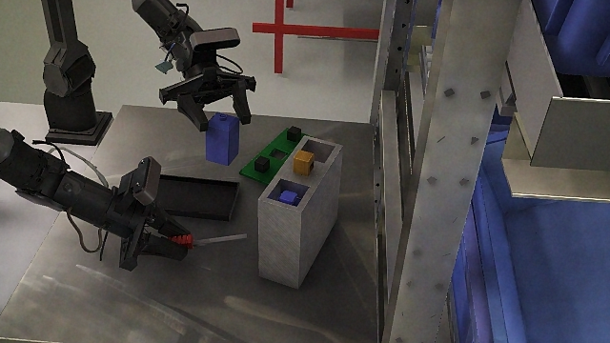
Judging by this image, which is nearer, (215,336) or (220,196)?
(215,336)

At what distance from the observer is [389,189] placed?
1107 millimetres

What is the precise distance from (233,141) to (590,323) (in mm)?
582

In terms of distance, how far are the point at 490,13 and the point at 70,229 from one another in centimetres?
78.3

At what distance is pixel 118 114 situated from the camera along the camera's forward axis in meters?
1.320

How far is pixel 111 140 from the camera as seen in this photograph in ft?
4.096

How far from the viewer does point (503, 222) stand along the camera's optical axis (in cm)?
98.1

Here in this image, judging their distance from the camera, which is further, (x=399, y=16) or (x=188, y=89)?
(x=399, y=16)

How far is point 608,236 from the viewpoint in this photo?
89.4 centimetres

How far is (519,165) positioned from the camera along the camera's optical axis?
529 millimetres

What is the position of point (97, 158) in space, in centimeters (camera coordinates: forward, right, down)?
(120.1, -38.9, -2.4)

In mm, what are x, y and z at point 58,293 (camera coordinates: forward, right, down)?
(942, -363, 180)

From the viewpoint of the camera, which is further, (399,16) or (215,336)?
(399,16)

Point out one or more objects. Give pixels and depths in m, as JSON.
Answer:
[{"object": "grey rectangular block", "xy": [313, 166], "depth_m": 0.938}]

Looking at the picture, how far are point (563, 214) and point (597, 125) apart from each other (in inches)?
21.85

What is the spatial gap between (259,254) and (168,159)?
35.1cm

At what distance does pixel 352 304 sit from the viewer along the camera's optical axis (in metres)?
0.945

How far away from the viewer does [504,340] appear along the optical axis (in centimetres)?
69.5
